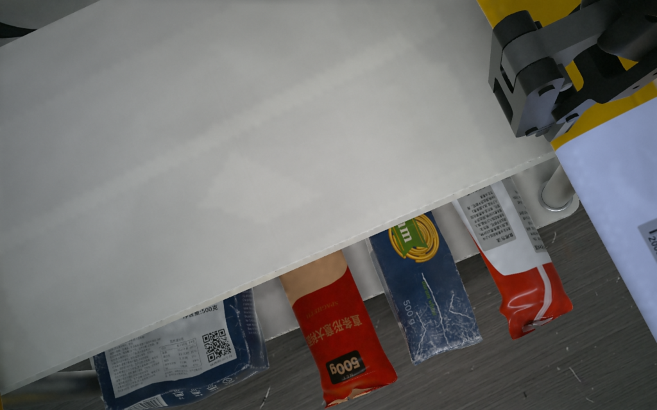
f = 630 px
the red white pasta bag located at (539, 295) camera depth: 538 mm
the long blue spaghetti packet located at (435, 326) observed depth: 544 mm
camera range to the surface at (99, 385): 560 mm
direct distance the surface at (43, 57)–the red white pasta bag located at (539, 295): 422 mm
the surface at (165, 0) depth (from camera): 370 mm
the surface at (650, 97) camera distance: 260 mm
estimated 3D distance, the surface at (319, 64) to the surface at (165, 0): 105 mm
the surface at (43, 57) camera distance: 375 mm
